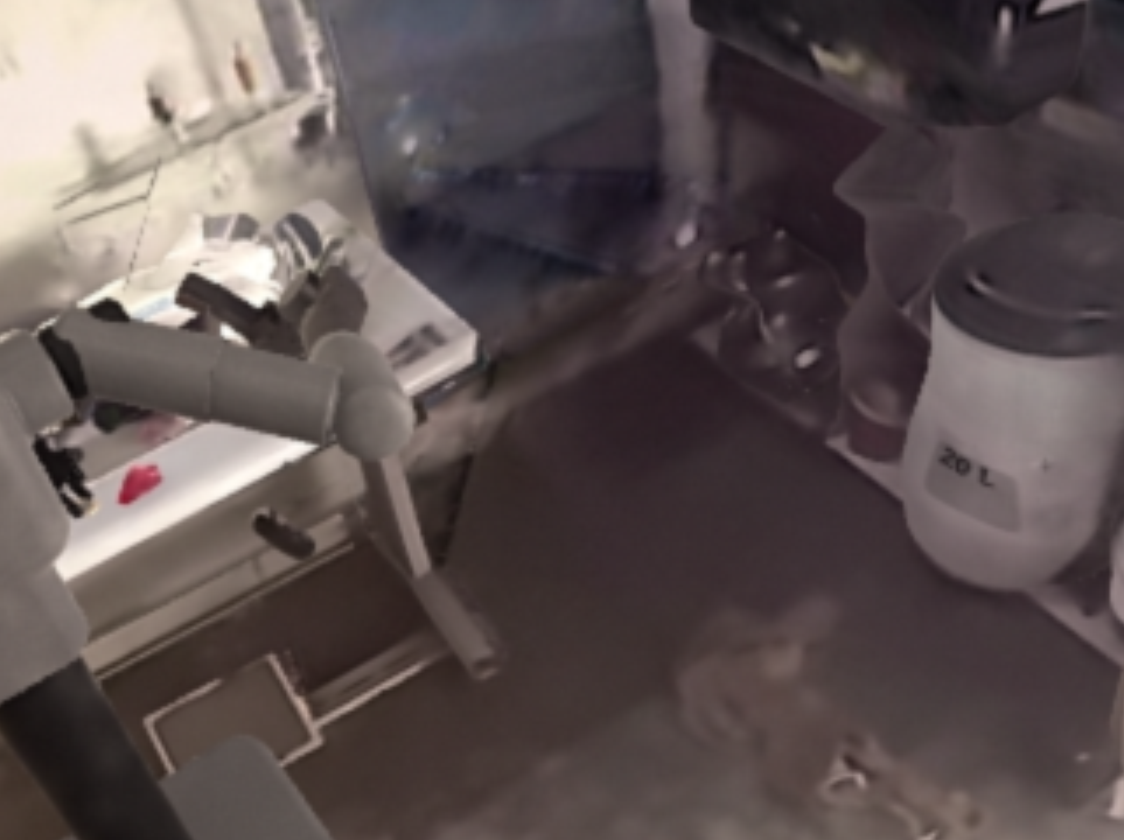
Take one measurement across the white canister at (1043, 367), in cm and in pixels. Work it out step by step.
Real size: about 63.1 cm
Edge pixels: (996, 583), (1078, 214)
Size in the image = sqrt((1078 - 996)^2 + (583 - 214)^2) = 378 px
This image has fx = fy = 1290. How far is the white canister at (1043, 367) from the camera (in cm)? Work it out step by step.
Depth = focal length * real size / size in the image = 1290 * 63.1 / 378 = 215.3 cm
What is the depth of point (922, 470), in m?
2.237
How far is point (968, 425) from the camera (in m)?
2.074
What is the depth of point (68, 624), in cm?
144.0
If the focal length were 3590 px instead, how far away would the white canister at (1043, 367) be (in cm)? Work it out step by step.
Depth = focal length * real size / size in the image = 3590 * 63.1 / 378 = 599.3 cm
